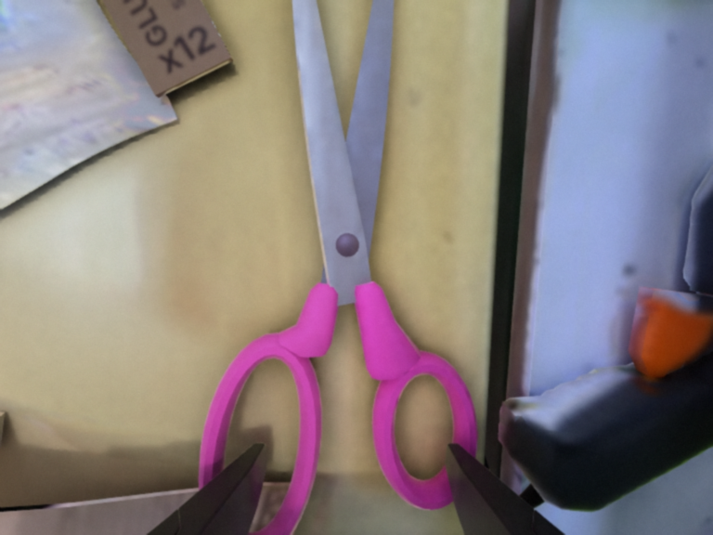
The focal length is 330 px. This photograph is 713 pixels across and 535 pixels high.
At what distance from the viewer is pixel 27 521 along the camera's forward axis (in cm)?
10.1

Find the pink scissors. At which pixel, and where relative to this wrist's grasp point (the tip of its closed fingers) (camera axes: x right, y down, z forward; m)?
(352,160), offset (-0.001, -0.105, -0.005)

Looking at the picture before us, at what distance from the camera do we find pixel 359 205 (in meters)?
0.118

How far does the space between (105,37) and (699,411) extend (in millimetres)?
223

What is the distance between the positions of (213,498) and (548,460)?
9.6cm

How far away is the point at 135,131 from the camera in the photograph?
0.118 m

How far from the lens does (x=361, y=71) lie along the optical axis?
0.375ft

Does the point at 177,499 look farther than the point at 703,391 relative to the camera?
Yes

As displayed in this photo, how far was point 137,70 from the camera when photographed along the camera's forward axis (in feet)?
0.379

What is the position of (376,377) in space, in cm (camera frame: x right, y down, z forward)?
(0.7, 4.1, 12.1)

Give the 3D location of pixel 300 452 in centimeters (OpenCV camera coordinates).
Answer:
(-2.0, 6.6, 11.6)

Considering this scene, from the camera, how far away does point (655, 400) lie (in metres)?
0.096

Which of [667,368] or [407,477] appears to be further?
[407,477]

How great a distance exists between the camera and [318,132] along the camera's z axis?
0.111m

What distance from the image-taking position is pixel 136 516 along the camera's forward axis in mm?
113

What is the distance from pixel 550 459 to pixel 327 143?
0.121 m
